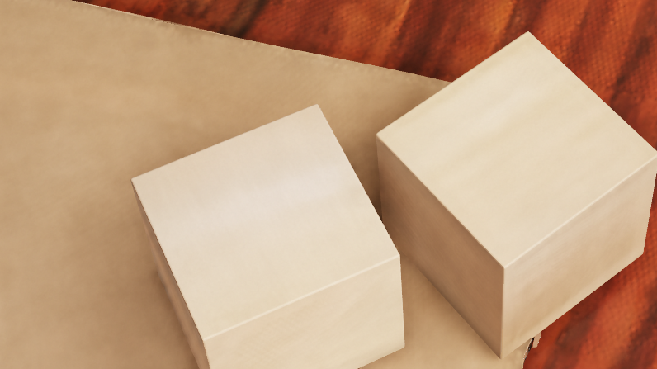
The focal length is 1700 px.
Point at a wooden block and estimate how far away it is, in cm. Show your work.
Location: (229, 237)
Endpoints: (170, 303), (380, 218)
Span in pixels = √((380 − 170)² + (303 − 218)²) = 227 px
Physical span ≈ 7.0 cm
Depth = focal length × physical span ÷ span in pixels = 1700 × 7.0 ÷ 227 = 52.4 cm
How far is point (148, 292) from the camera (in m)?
0.542
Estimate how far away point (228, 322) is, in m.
0.471
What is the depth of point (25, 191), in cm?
56.4
